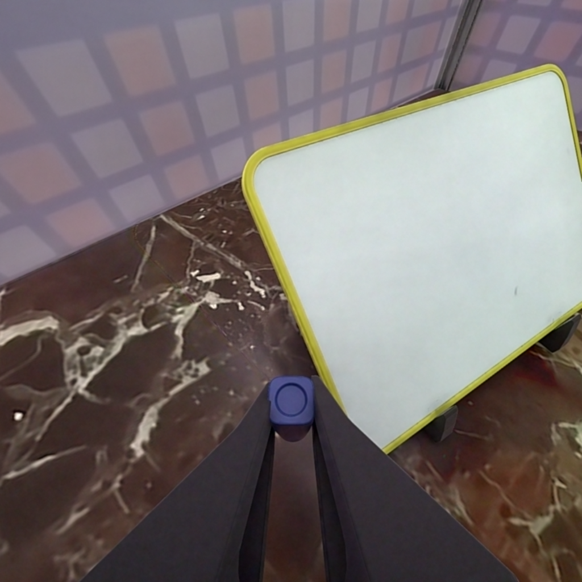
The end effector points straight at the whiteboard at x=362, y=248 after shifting 1.7 inches right and 1.5 inches up.
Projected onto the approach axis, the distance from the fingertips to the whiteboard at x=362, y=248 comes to 3.3 inches.
